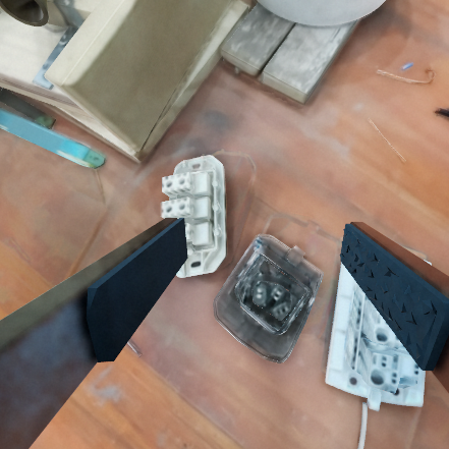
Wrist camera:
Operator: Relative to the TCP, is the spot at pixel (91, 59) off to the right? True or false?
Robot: false
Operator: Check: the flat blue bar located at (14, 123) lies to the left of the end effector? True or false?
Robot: true
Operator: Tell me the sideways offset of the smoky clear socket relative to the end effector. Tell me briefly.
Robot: Something like 0.6cm left.
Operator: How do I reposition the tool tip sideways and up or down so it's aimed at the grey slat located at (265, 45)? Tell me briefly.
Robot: Approximately 0.2cm right and 14.0cm up.
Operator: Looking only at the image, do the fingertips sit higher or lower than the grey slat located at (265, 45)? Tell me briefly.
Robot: The fingertips are lower in the image.
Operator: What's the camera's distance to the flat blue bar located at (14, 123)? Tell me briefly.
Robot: 20.6cm from the camera.
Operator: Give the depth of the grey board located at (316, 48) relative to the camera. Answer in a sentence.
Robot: It's roughly 20.5cm from the lens.
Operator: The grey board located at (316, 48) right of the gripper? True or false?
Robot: true
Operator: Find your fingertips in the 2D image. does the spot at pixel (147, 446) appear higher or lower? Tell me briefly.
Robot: In the 2D image, the spot at pixel (147, 446) appears lower than the fingertips.
